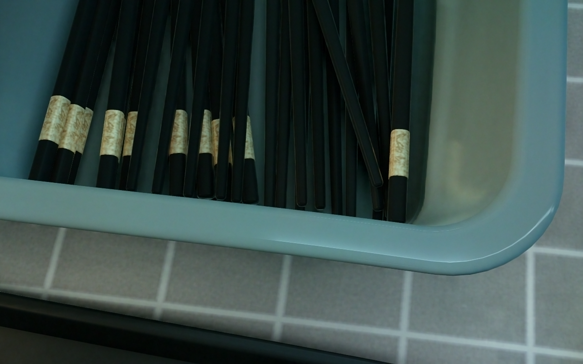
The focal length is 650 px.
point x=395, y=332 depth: 25.4 cm
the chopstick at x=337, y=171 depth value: 26.9 cm
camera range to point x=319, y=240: 17.4 cm
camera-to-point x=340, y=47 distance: 27.8 cm
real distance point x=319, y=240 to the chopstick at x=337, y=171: 9.8 cm
